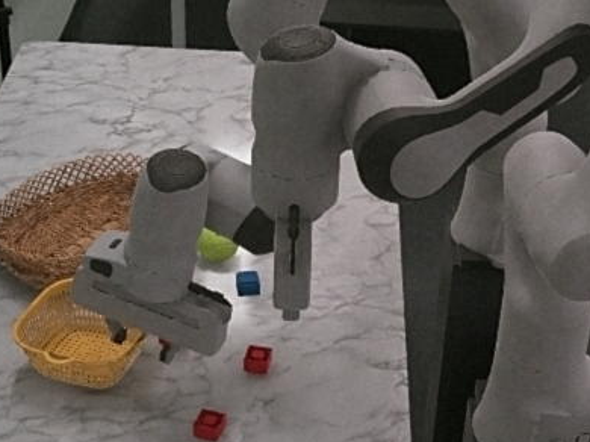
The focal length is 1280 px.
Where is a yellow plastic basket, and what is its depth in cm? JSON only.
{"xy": [56, 364], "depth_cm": 157.1}
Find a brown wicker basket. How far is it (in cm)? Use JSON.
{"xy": [90, 215], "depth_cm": 194.0}
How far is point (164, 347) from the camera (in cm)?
164.9
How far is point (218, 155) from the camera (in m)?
1.592
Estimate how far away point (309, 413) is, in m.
1.645
